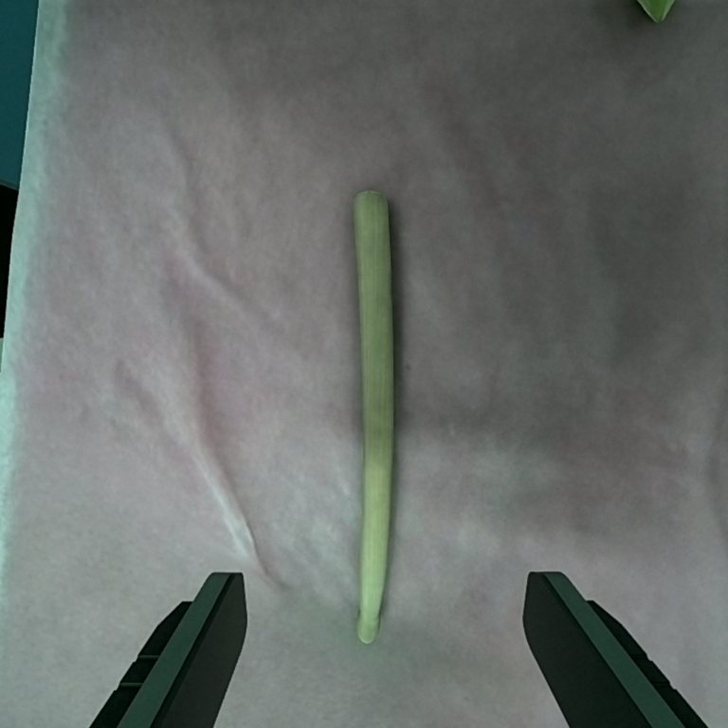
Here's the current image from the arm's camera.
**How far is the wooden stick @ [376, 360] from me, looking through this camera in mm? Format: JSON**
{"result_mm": 125}

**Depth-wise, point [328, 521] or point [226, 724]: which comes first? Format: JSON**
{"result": "point [328, 521]"}

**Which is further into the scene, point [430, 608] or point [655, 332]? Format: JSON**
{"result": "point [430, 608]"}

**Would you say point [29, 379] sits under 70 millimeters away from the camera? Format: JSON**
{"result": false}

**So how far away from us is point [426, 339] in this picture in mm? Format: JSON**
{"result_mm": 139}

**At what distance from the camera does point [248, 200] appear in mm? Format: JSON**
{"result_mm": 127}

